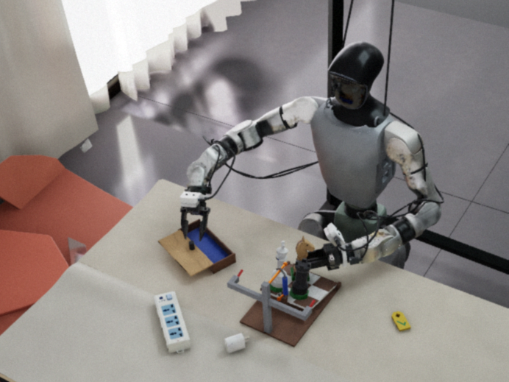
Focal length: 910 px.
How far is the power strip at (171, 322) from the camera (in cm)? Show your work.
Physical size ≈ 5.9 cm
Edge pixels: (161, 326), (183, 319)
Size in pixels = √((183 − 161)² + (326 − 319)²) = 23 px
Depth = focal length × physical size / size in pixels = 910 × 5.9 / 23 = 233.4 cm
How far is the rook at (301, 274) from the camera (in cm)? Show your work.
Physical size ≈ 9.2 cm
Edge pixels: (299, 294), (303, 258)
Size in pixels = √((303 − 299)² + (294 − 258)²) = 36 px
Depth = focal length × physical size / size in pixels = 910 × 9.2 / 36 = 232.6 cm
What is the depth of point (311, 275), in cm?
236.1
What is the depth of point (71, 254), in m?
3.600
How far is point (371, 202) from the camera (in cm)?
250.4
